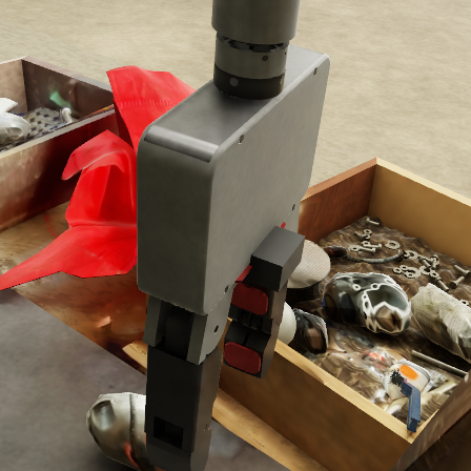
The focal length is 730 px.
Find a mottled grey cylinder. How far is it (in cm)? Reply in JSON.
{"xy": [464, 322], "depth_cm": 79.3}
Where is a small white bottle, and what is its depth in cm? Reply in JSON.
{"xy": [412, 377], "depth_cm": 76.5}
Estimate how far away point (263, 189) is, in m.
0.454
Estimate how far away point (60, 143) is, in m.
1.016
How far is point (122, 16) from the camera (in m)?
1.825
